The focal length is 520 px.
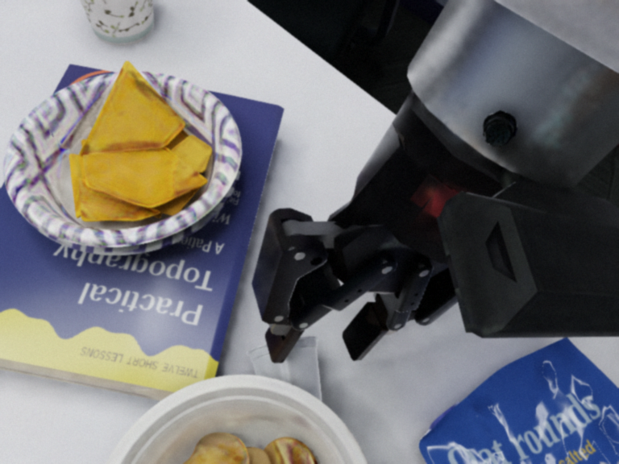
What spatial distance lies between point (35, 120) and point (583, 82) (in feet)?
1.083

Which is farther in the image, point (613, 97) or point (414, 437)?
point (414, 437)

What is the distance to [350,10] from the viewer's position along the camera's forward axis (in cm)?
103.6

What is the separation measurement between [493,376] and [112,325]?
251 millimetres

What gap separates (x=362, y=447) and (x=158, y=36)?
0.426 m

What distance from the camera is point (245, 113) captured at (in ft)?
1.392

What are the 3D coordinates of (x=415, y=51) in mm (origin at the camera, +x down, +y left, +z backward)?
(-573, -336, -1639)

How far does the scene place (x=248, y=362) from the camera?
371mm

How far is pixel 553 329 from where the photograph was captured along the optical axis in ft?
0.503

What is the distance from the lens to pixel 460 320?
400 mm

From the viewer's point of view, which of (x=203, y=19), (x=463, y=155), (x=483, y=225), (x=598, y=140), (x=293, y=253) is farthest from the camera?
(x=203, y=19)

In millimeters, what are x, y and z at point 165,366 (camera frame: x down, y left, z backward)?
(84, 89, -321)

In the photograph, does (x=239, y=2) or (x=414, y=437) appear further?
(x=239, y=2)

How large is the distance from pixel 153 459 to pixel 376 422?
148 mm

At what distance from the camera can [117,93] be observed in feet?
1.223

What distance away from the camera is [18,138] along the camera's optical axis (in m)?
0.339

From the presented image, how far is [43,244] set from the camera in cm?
35.4
